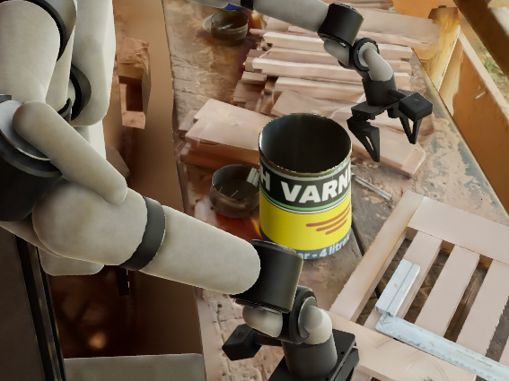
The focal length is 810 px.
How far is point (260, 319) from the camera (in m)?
0.776
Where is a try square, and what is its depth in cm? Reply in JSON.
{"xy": [463, 359], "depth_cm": 119.0}
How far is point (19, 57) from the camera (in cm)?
71.0
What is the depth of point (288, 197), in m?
1.318
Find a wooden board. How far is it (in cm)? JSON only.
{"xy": [235, 148], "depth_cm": 153.3}
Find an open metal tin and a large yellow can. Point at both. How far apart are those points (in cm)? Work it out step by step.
Open metal tin: pixel (233, 30), depth ≈ 192.2 cm
Large yellow can: pixel (287, 175), depth ≈ 129.1 cm
Gap across the image ≈ 31.5 cm
Depth gap = 192.2 − 129.1 = 63.1 cm
Distance = √(gap across the image² + depth gap²) = √(31.5² + 63.1²) = 70.5 cm
